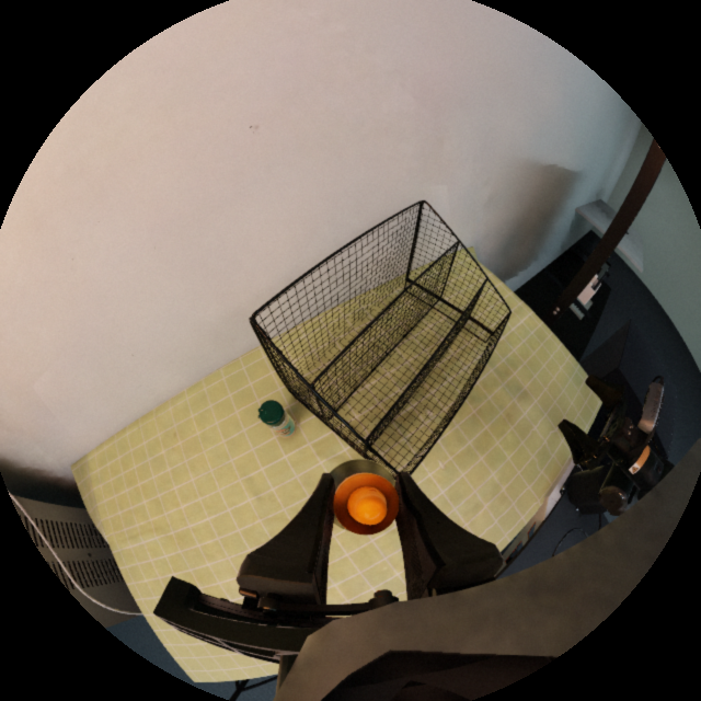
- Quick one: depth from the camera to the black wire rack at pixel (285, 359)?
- 252 mm.
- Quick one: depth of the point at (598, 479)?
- 250 mm.
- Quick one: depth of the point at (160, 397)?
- 424 mm.
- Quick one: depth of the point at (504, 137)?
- 376 mm.
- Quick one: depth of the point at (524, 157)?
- 464 mm.
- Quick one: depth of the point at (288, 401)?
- 449 mm.
